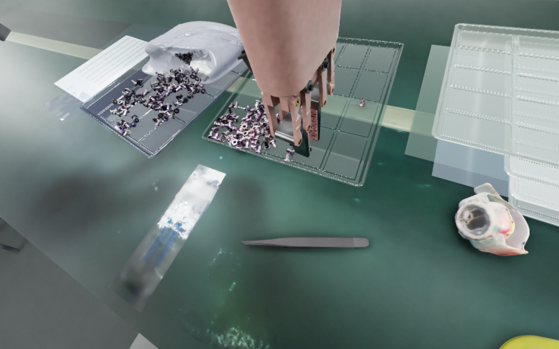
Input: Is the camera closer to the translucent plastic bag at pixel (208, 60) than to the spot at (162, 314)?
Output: no
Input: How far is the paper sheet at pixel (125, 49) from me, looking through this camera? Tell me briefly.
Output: In this image, the depth of the paper sheet at pixel (125, 49) is roughly 50.7 cm.
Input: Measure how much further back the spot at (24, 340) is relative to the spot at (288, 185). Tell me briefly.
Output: With the spot at (288, 185) set to zero depth, the spot at (24, 340) sits at 64.8 cm.
